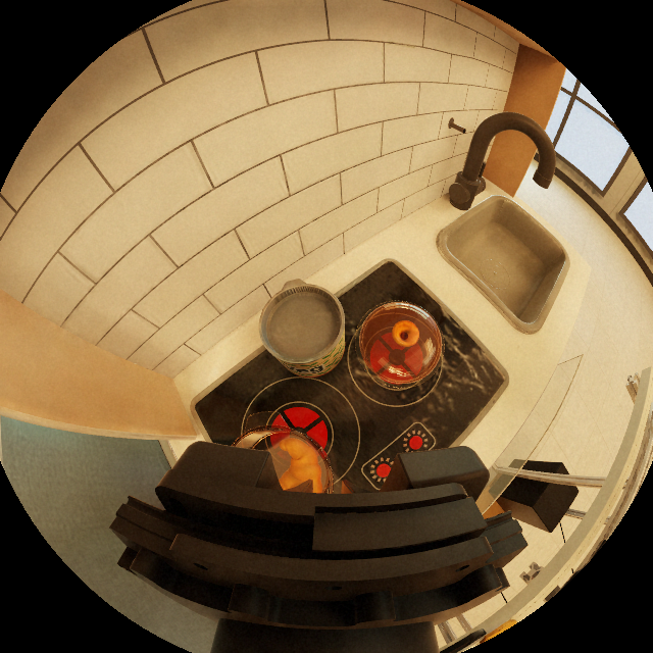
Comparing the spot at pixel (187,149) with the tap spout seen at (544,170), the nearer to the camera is the spot at pixel (187,149).
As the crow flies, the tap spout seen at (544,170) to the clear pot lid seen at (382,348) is 30 centimetres.
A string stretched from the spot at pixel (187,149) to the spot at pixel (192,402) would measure 22 centimetres.
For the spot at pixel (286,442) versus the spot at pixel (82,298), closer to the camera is the spot at pixel (82,298).
